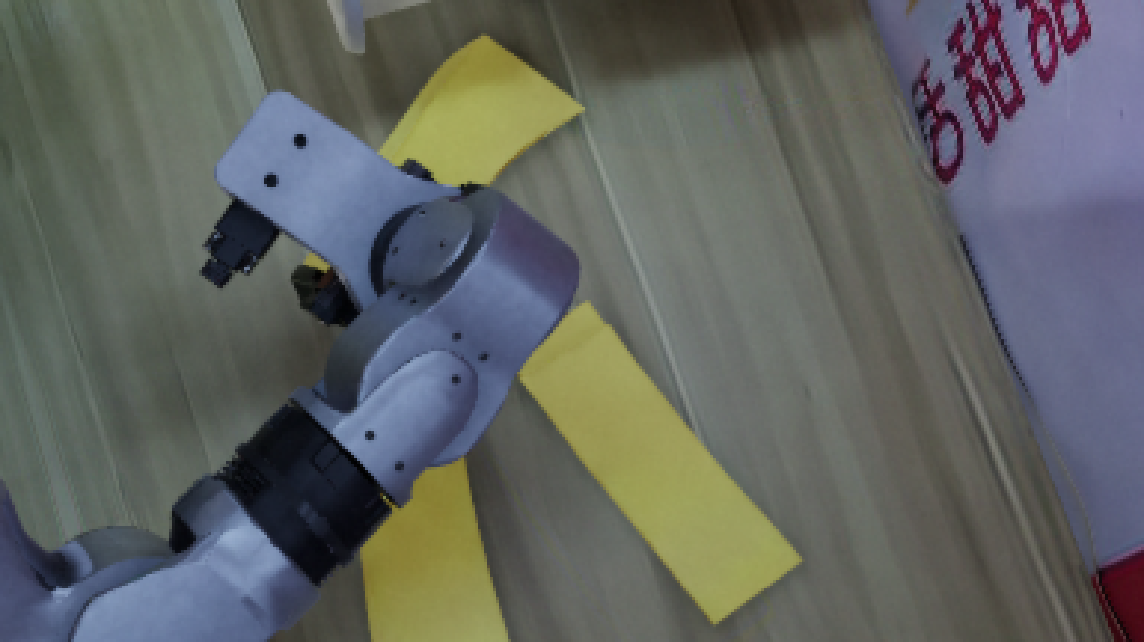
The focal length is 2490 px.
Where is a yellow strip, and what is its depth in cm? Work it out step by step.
Location: (729, 548)
Endpoints: (611, 496), (692, 431)
Size in the image = sqrt((692 - 611)**2 + (496 - 431)**2) = 104 px
True size ~ 5.0 cm
Depth = focal length * true size / size in the image = 2490 * 5.0 / 104 = 119.7 cm
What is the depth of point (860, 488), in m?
1.20
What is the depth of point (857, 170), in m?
1.23
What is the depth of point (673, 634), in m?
1.17
